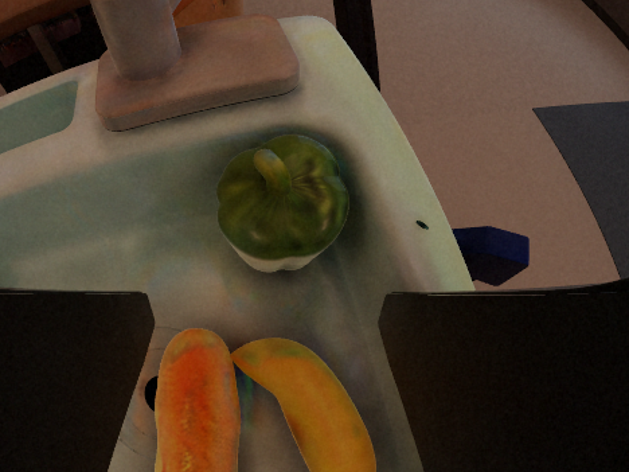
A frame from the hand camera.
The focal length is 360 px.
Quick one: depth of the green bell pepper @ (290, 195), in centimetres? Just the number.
11.6
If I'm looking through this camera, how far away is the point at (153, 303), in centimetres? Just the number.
15.4
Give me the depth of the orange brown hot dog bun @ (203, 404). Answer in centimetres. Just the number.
11.9
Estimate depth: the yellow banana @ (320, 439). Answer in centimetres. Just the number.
11.6
